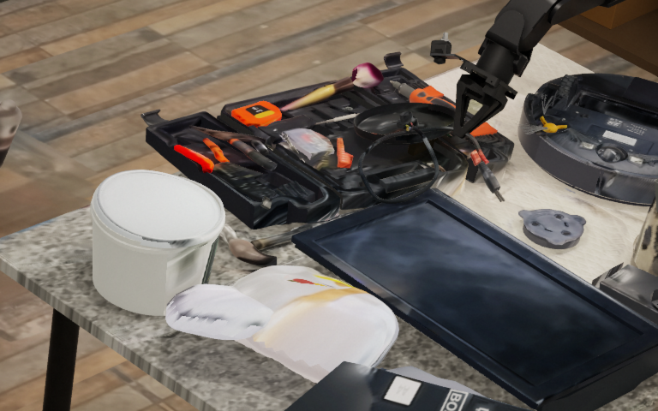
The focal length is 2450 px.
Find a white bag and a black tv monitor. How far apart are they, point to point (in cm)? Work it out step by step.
White bag: at (300, 305), depth ≈ 318.7 cm
Black tv monitor: at (481, 316), depth ≈ 331.3 cm
Difference across the image ≈ 24.5 cm
Depth difference = 331.3 - 318.7 = 12.6 cm
Straight-line distance = √(difference across the image² + depth difference²) = √(24.5² + 12.6²) = 27.6 cm
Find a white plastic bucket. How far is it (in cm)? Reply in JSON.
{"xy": [160, 275], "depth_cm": 325.7}
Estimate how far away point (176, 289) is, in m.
3.281
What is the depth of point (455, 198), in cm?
369.0
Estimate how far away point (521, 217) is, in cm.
366.9
